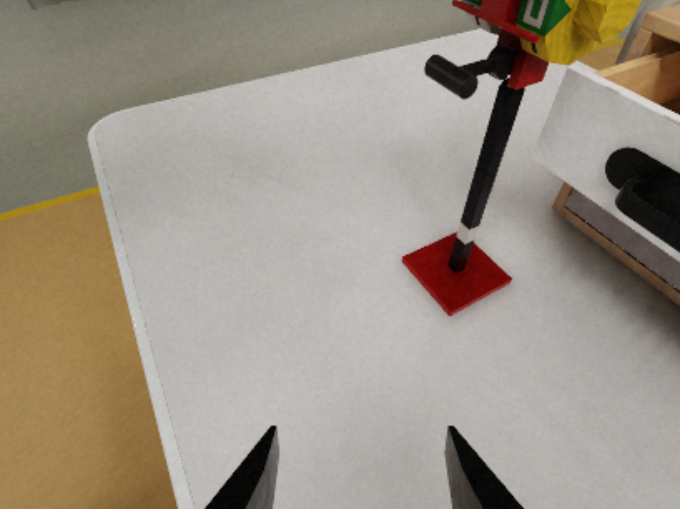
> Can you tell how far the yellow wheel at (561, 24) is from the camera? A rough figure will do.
0.20 m
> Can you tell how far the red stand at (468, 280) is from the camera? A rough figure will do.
0.39 m
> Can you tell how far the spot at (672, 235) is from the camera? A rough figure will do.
0.23 m
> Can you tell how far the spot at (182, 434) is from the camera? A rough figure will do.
0.31 m
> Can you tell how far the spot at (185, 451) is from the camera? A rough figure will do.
0.30 m
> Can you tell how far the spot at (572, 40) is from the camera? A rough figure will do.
0.21 m
